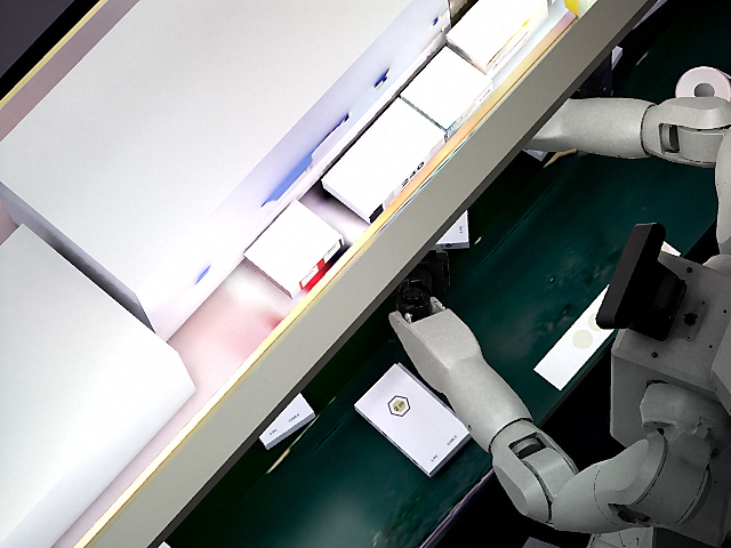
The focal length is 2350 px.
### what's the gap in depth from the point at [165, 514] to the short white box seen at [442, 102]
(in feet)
Around 2.0 feet.

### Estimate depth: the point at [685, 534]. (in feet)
Around 14.1 feet.

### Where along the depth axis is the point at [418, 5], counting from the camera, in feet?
Around 12.7 feet.

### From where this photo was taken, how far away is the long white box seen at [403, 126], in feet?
Around 13.1 feet.

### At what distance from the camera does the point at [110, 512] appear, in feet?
Around 12.5 feet.

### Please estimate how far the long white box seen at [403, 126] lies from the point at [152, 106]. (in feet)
Around 1.5 feet.

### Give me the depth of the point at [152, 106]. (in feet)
Around 12.5 feet.

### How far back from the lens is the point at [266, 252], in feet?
Around 12.8 feet.

